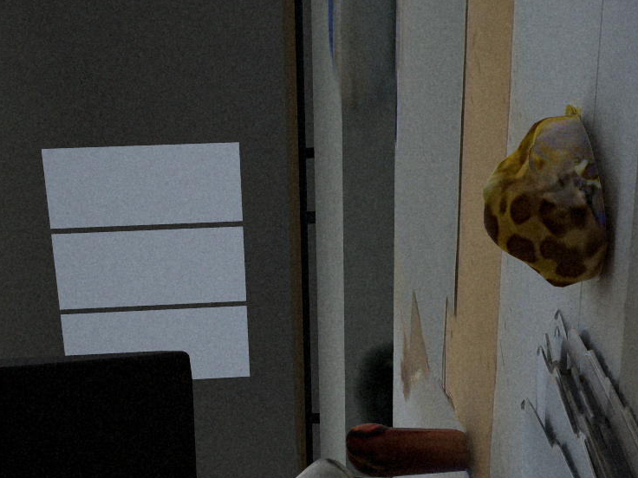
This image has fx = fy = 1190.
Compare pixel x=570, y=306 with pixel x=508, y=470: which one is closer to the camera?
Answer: Pixel x=570, y=306
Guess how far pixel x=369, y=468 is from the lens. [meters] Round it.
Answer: 1.05 m
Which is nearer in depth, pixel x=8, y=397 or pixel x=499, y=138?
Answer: Pixel x=8, y=397
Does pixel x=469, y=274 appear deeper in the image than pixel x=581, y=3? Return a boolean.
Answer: True
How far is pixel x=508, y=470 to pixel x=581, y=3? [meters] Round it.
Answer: 0.40 m
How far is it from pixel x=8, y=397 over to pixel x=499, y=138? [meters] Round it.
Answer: 0.86 m
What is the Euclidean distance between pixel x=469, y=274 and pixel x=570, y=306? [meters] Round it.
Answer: 0.34 m
